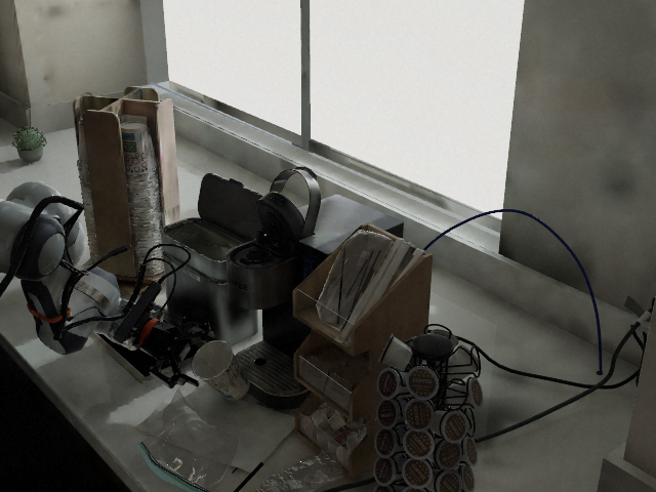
Operator: I'm trying to figure out if the long thin packet at pixel (390, 274) or the white patterned paper cup at pixel (219, 363) is closer to the camera. Which?
Robot: The long thin packet, by the look of it.
Operator: Camera-to-pixel (53, 447) range? A rough figure will do.
Robot: Around 2.0m.
Operator: Pixel (618, 213) vs the clear plastic bag at pixel (318, 476): is the first one farther from the camera? Write 1 for yes and 0 for no.
Robot: 1
Operator: Checking: how far is the clear plastic bag at pixel (318, 476) from pixel (504, 437)? A rough figure will do.
Robot: Looks like 0.4m.
Operator: What's the distance to pixel (263, 360) from the camera position? A rough figure will do.
Robot: Looks like 1.8m.
